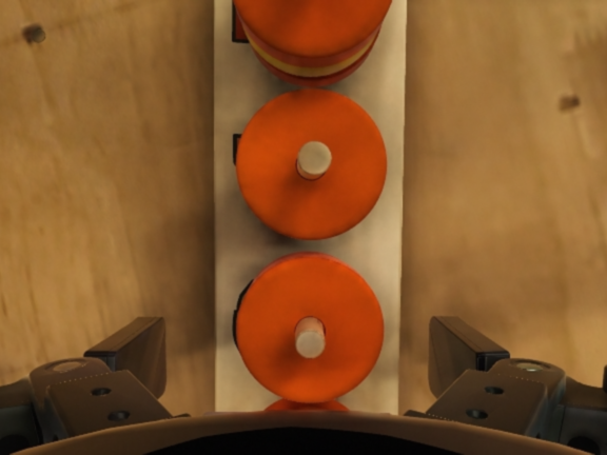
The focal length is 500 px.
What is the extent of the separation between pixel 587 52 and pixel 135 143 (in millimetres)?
139

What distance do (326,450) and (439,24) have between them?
15.0 centimetres

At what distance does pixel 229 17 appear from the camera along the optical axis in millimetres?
137

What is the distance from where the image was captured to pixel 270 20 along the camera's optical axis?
0.107 m

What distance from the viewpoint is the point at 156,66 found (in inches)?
5.89

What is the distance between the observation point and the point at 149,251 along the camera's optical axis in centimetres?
15.3

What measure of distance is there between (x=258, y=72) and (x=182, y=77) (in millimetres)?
27

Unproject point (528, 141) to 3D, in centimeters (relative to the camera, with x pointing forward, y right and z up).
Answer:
(15.1, 6.8, 2.6)

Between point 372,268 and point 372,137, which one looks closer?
point 372,137

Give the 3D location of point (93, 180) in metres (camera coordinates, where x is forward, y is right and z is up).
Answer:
(0.152, -0.064, 0.014)

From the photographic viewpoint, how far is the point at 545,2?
0.149 meters

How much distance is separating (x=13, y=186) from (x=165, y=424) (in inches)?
6.27

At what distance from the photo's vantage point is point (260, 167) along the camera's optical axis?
119mm

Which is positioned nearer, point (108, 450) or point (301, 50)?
point (108, 450)

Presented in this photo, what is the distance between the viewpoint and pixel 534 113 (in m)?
0.151

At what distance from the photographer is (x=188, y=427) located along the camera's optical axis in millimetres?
17

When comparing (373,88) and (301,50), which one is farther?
(373,88)

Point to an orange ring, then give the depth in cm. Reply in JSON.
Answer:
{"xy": [266, 164], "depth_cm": 11.9}
